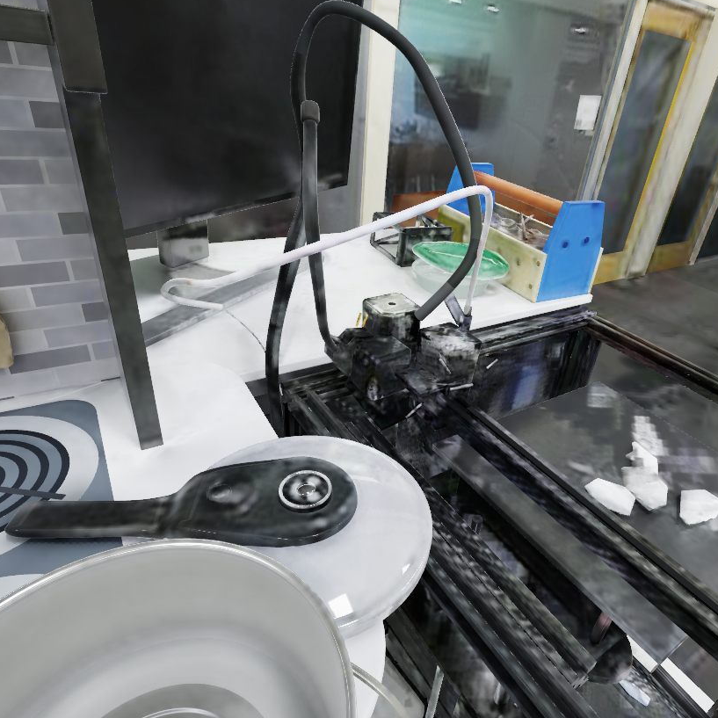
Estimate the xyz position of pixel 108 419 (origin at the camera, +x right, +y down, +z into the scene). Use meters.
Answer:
(-0.152, 0.038, 0.333)

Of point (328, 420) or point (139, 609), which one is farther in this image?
point (328, 420)

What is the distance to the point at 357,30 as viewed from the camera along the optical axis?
72.7cm

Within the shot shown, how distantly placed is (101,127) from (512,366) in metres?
0.565

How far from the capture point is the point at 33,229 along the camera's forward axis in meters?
0.311

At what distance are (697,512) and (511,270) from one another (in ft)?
1.312

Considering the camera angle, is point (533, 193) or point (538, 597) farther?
point (533, 193)

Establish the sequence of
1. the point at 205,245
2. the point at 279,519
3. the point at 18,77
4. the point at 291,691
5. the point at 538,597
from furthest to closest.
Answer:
the point at 205,245 → the point at 538,597 → the point at 18,77 → the point at 279,519 → the point at 291,691

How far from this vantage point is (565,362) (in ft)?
2.157

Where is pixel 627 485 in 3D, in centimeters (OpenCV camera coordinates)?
(22.7, 10.7, 39.7)

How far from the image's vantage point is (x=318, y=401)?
42.6 centimetres

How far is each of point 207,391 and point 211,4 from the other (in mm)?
411

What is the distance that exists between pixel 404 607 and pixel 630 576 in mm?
162

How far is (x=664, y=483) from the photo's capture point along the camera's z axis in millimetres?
392

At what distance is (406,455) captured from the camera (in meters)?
0.881

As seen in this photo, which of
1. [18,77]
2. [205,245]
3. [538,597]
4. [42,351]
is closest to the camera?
[18,77]

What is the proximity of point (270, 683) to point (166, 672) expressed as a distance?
1.55 inches

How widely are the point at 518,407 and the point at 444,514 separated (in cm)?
45.5

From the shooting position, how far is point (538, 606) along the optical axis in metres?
0.264

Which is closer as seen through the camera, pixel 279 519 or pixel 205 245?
pixel 279 519

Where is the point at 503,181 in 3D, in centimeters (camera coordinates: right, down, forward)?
(21.8, -26.2, 73.4)

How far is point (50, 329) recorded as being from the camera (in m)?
0.340

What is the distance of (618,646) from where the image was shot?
1.097ft
